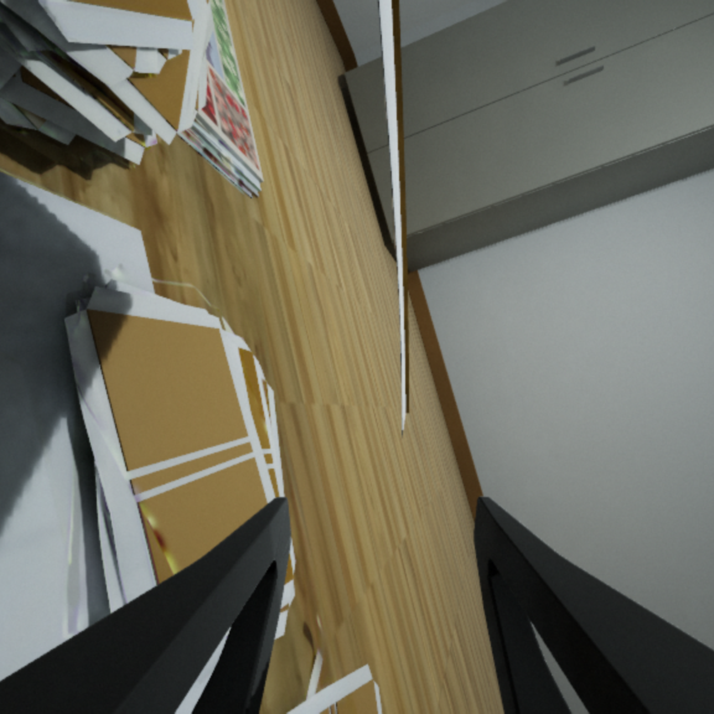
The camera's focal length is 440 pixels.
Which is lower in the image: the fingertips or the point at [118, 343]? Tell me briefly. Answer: In the image, the fingertips appear lower than the point at [118, 343].
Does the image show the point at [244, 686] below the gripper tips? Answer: Yes.
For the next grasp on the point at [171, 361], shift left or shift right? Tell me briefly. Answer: Left.
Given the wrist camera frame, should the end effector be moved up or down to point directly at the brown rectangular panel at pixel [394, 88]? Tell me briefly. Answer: Camera frame says up.
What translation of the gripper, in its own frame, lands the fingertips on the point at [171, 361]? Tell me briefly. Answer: Shift 18.2 cm left, 6.5 cm down and 26.1 cm forward.
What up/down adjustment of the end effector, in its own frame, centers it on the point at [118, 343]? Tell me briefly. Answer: Move 3.4 cm down.
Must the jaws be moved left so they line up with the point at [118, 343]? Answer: yes
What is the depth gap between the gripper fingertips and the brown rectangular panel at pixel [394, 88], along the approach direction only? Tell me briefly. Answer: About 1.3 cm, forward only.
